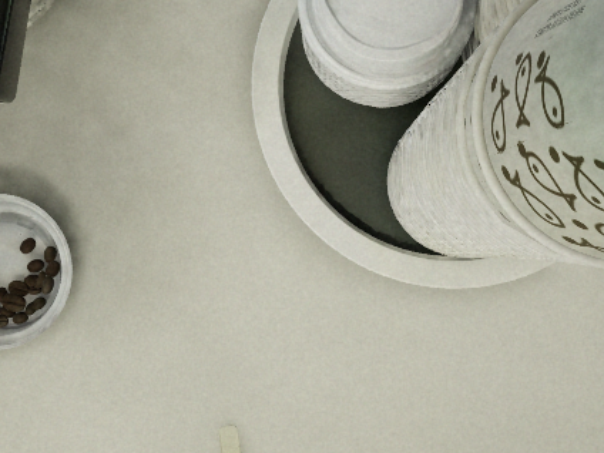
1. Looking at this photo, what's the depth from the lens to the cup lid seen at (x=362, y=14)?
43.4 centimetres
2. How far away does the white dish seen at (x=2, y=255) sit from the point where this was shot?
51.9 centimetres
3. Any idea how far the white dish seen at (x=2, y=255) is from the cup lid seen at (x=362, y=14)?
26.4 centimetres
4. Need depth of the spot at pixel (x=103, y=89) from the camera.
52.6 centimetres
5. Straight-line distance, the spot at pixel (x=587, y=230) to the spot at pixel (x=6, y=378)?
40.6 centimetres
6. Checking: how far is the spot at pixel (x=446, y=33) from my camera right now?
42.8 centimetres
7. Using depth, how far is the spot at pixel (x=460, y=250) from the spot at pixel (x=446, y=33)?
10.8 centimetres
